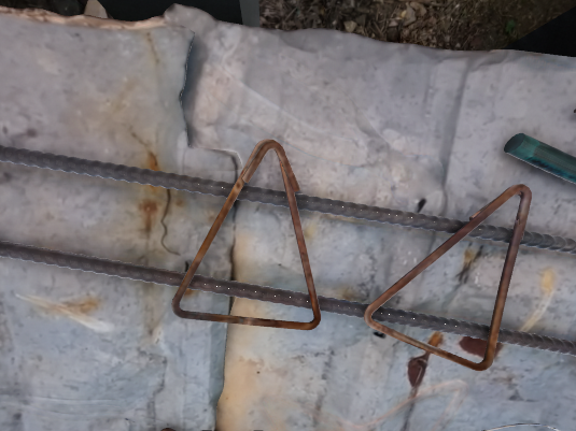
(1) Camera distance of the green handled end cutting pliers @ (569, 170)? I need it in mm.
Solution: About 201 mm
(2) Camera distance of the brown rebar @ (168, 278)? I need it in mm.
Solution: About 173 mm
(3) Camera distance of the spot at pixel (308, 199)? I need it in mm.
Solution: About 179 mm
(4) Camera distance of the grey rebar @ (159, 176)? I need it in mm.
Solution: About 167 mm
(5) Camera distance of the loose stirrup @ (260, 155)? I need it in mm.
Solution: About 165 mm
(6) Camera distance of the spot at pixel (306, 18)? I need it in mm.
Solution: About 1086 mm
